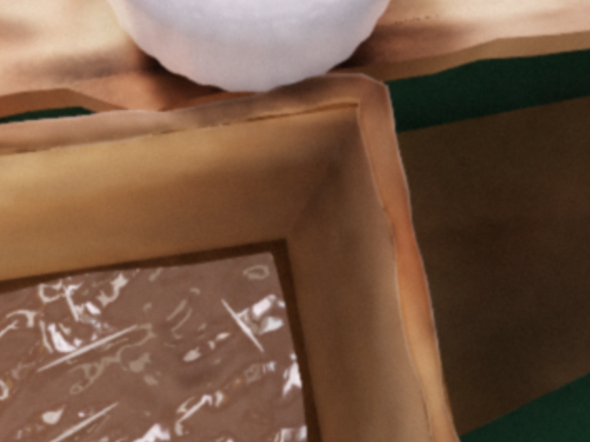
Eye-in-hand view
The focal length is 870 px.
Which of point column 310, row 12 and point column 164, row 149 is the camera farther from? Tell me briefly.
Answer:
Point column 164, row 149 is more distant.
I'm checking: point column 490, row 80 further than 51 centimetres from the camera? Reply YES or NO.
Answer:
YES
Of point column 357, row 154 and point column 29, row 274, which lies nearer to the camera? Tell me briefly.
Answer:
Point column 357, row 154 is closer.
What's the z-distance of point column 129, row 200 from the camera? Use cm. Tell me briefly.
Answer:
Around 26.0 centimetres.
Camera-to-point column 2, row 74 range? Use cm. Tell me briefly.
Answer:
I'd say 18.4 centimetres.
